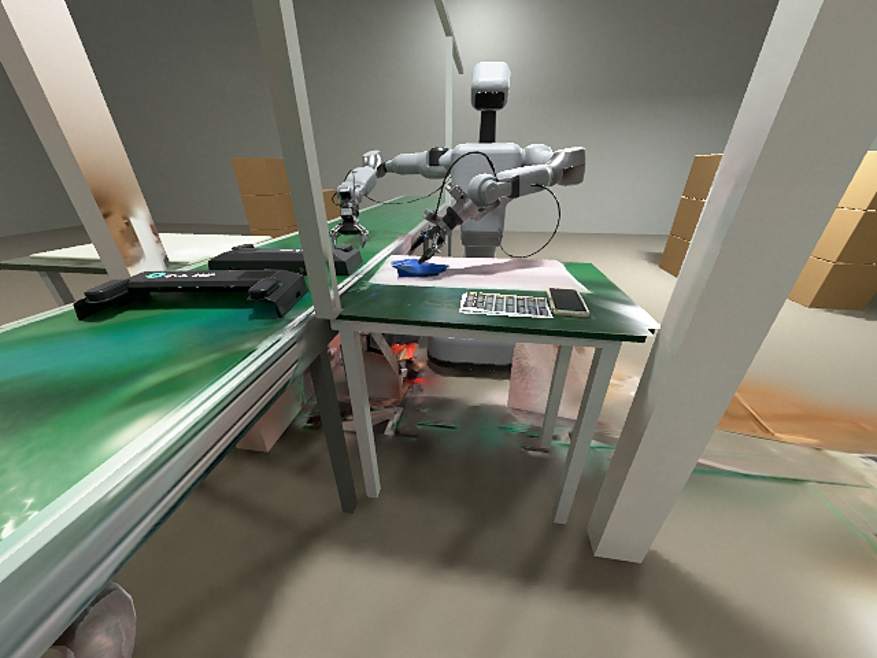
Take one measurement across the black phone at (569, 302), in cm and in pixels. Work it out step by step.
Actual size ≈ 8.8 cm
Opposite edges: (549, 302), (583, 302)
Size in pixels = 583 - 549 = 34 px
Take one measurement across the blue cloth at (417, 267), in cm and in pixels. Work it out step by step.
Actual size ≈ 18.0 cm
Opposite edges: (394, 267), (448, 267)
Size in pixels = 448 - 394 = 54 px
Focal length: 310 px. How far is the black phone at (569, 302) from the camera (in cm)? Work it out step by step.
Distance = focal length * actual size / size in pixels = 310 * 8.8 / 34 = 80.2 cm
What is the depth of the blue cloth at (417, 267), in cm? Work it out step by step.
Distance = focal length * actual size / size in pixels = 310 * 18.0 / 54 = 103.3 cm
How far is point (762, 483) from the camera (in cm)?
122.7
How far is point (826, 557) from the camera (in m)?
0.99
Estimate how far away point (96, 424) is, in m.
0.44
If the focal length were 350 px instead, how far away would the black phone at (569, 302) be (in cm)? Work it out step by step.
Distance = focal length * actual size / size in pixels = 350 * 8.8 / 34 = 90.6 cm
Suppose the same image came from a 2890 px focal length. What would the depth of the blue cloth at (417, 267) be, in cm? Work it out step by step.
Distance = focal length * actual size / size in pixels = 2890 * 18.0 / 54 = 963.3 cm
